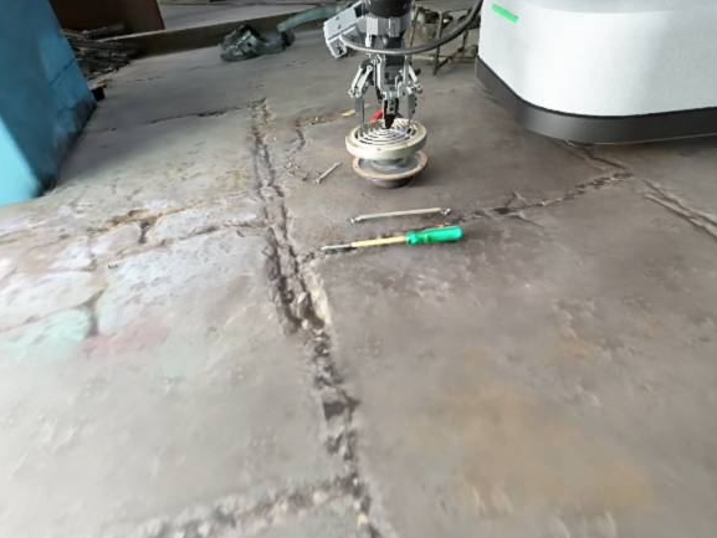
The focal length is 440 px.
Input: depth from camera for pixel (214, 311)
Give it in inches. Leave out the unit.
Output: 23
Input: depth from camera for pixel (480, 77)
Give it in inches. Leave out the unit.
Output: 42
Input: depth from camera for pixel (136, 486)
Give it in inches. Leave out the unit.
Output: 16
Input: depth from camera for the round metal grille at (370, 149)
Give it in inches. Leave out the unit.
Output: 30
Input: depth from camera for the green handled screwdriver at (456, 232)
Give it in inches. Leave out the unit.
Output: 26
